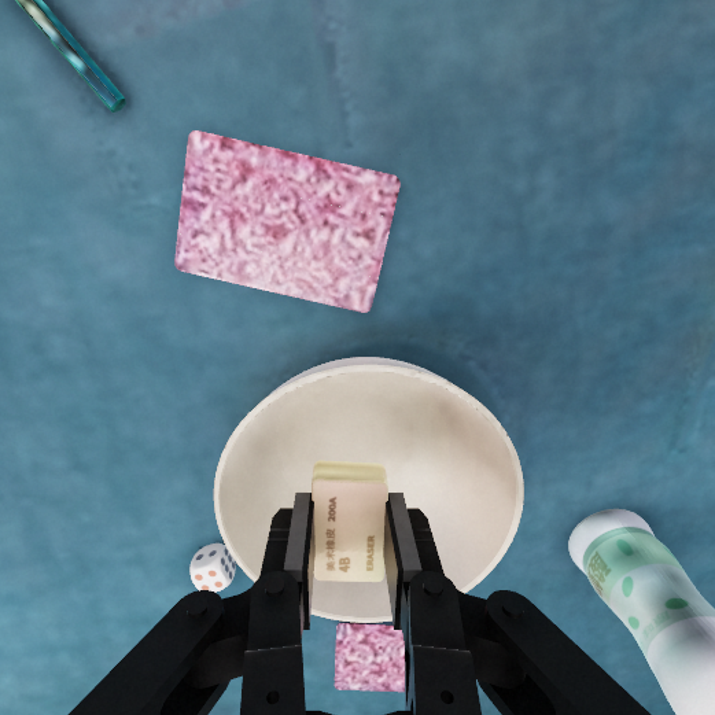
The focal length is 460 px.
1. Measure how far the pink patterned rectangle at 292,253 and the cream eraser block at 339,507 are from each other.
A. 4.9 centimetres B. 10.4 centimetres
B
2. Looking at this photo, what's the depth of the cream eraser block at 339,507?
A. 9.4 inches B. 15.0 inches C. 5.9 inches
C
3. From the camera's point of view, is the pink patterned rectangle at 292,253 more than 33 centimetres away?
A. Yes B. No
B
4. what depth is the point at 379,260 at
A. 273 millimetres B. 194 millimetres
B
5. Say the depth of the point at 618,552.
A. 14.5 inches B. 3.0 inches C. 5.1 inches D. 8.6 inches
D
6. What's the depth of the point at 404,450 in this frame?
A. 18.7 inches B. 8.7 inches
B
